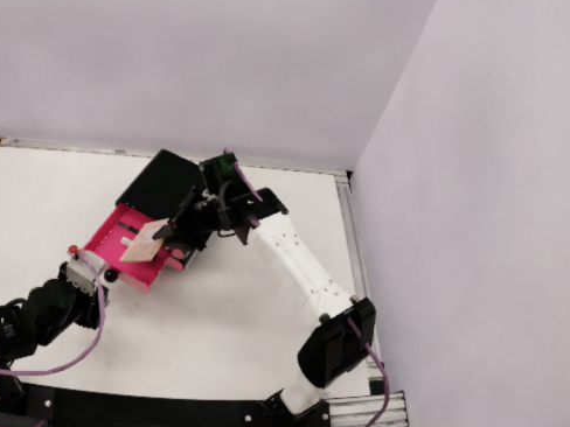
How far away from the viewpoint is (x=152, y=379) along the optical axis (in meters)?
0.868

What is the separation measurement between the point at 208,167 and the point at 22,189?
2.383ft

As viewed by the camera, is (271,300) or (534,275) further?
(271,300)

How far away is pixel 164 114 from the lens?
1.152 m

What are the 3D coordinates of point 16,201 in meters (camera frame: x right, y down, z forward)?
(-0.750, -0.028, 1.030)

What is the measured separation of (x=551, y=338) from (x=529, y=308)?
0.235 ft

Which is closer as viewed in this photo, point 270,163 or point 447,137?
point 447,137

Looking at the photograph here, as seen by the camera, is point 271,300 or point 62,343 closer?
point 62,343

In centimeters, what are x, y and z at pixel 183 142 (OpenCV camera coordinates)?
(-30.5, -21.3, 125.0)

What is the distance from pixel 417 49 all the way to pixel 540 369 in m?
0.811

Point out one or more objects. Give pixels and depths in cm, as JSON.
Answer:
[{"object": "brown pink eyeshadow palette", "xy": [141, 242], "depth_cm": 81.9}]

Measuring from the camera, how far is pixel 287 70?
107.0 centimetres

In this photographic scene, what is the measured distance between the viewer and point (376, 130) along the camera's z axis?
125.8cm

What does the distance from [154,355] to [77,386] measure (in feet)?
0.636

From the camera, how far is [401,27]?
3.215 feet

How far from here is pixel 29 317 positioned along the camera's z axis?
562 millimetres

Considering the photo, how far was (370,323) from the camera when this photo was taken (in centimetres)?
56.7

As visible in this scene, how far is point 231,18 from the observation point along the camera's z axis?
92.7 centimetres
